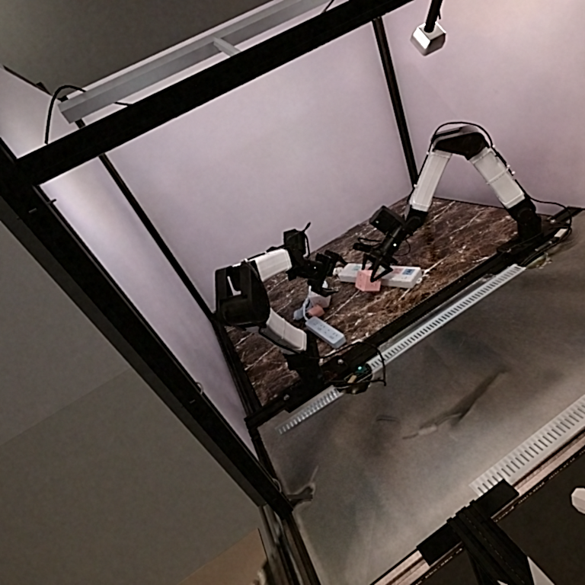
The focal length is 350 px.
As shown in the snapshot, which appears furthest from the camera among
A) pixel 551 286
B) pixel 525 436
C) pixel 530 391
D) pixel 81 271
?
pixel 551 286

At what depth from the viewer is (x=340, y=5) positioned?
429 millimetres

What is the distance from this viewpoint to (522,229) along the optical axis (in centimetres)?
106.0

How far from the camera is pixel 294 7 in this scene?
0.49 m

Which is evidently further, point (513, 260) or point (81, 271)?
point (513, 260)

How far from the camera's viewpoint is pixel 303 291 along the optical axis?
141.2 centimetres

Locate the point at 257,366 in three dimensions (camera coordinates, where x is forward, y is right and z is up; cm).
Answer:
(114.3, -11.2, -24.0)

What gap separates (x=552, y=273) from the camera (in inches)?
37.36

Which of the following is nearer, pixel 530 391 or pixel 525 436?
pixel 525 436

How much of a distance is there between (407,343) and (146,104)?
2.667ft

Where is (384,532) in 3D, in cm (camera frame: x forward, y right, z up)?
(61.9, 16.1, -42.1)

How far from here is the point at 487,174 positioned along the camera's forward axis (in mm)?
989

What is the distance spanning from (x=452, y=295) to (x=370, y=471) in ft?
1.89

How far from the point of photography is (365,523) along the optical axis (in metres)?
0.64

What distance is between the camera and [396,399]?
82.8 centimetres

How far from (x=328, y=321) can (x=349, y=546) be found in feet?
2.17

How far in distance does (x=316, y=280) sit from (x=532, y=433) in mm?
613
